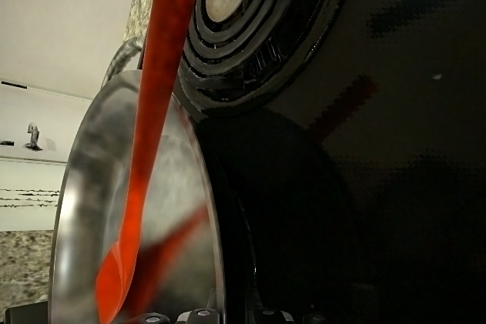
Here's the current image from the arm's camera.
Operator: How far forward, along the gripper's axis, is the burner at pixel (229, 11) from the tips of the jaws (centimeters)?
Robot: 3.4 cm
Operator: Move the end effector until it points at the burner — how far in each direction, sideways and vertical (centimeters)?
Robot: 0.2 cm left; 18.8 cm up
